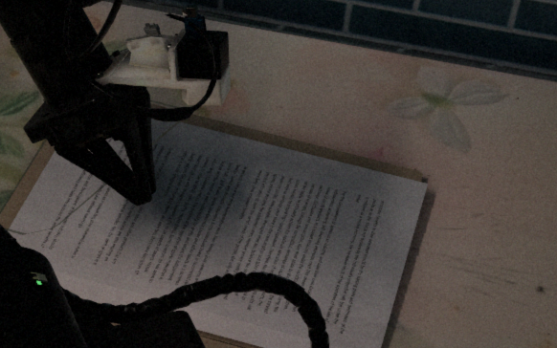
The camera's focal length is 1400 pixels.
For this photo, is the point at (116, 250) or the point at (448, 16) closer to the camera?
The point at (116, 250) is nearer.
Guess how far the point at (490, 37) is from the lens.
I'd say 53 inches.
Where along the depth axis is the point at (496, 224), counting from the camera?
The camera is 45 inches from the point at (496, 224).
